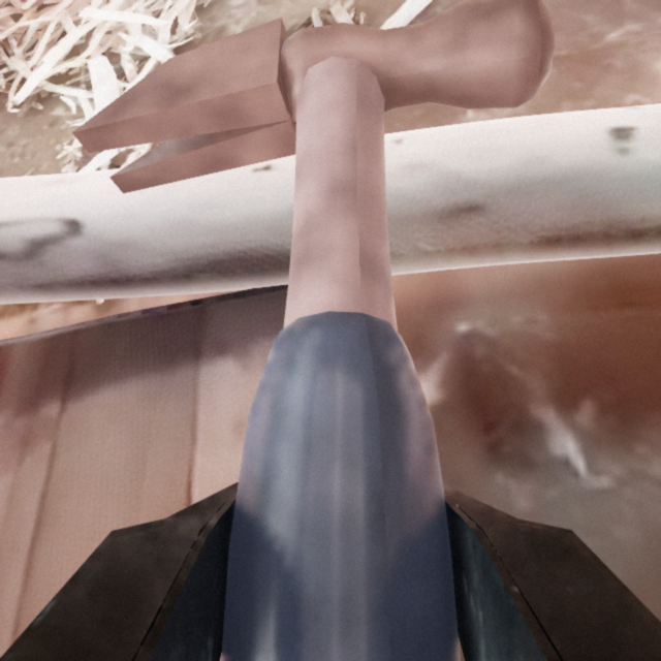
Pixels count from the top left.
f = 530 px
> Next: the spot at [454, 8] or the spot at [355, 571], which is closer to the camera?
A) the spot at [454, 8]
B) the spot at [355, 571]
B
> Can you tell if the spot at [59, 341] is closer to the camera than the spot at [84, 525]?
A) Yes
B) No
B
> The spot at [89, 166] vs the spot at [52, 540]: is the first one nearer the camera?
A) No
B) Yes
A
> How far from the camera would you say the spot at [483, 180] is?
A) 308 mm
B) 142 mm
B
